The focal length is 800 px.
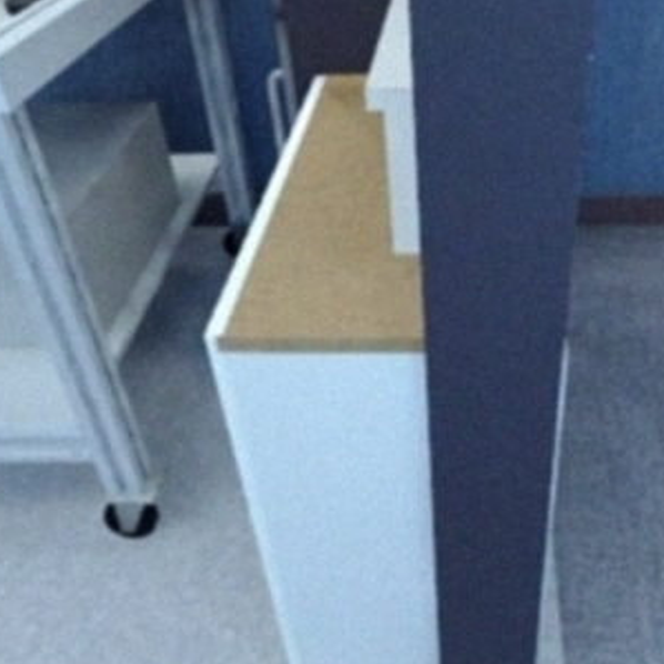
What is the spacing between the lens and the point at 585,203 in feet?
4.646

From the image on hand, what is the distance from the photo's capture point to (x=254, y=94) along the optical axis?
140.7 centimetres

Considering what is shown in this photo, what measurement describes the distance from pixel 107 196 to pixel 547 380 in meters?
0.659

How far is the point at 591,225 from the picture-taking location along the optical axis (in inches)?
56.71

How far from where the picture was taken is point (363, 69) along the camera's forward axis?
34.71 inches

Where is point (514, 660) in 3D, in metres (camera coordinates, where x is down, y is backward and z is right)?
(0.284, -0.669, 0.159)

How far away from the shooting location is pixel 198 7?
1206 millimetres

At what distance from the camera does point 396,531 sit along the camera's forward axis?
0.606 meters

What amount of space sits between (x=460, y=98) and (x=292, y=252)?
0.231m

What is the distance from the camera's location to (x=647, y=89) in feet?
4.221

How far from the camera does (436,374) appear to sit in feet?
1.608

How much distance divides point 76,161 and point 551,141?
2.411 feet

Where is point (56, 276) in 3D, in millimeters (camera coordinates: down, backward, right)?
(-48, -736, -236)

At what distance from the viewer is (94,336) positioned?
0.811 m

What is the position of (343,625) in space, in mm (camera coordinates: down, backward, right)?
(254, -689, 13)
